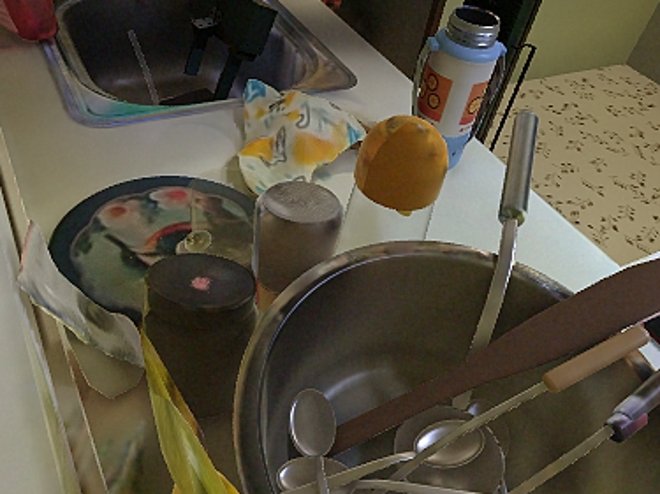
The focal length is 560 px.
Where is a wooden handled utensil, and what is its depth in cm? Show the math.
Location: (618, 348)
Opposite edges: (406, 463), (647, 330)
Span in pixels = sqrt((647 - 406)^2 + (463 - 330)^2) = 275 px
True span ≈ 17.5 cm
Distance from the camera = focal length * true span / span in pixels = 560 * 17.5 / 275 = 35.6 cm
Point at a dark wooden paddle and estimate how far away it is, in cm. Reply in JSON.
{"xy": [655, 282], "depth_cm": 37.4}
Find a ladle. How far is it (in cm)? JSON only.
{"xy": [523, 160], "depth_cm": 44.9}
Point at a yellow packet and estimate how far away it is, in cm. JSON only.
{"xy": [176, 452], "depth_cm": 24.1}
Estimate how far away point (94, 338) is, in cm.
36.0
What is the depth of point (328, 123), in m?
0.64
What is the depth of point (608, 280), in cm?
38.3
